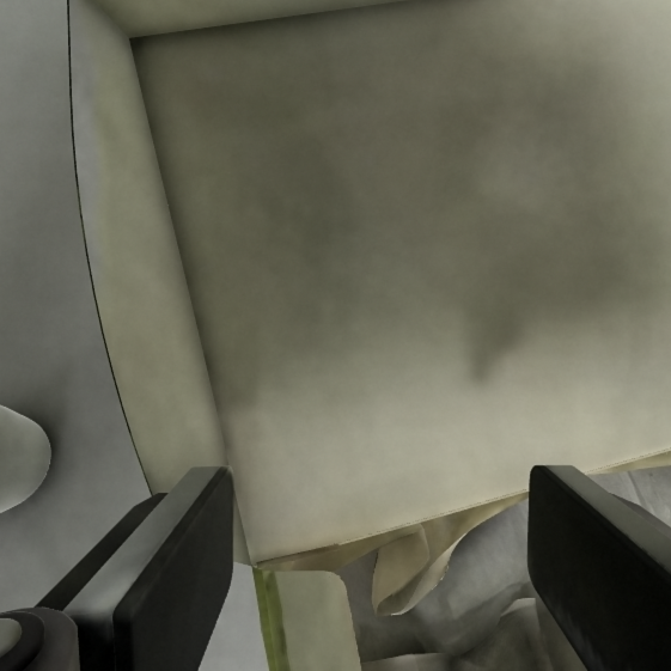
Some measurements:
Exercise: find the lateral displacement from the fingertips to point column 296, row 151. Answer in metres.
left 0.019
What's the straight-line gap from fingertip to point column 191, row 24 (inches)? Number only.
4.6
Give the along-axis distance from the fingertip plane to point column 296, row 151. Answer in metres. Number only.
0.037
